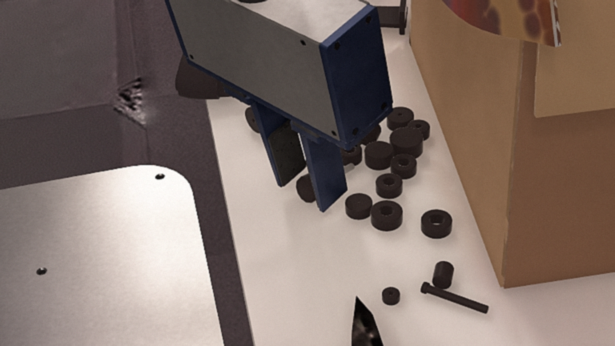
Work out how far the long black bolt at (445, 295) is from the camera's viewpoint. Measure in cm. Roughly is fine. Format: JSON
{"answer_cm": 68}
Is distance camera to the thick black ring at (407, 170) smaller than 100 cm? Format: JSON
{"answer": true}
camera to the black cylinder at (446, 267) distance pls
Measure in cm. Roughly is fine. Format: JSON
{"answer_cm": 69}
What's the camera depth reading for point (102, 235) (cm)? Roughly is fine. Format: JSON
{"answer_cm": 127}
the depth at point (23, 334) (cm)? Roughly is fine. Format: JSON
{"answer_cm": 115}
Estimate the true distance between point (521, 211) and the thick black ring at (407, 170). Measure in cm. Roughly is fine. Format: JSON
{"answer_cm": 14}
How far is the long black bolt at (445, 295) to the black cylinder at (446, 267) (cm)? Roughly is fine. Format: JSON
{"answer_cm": 2}
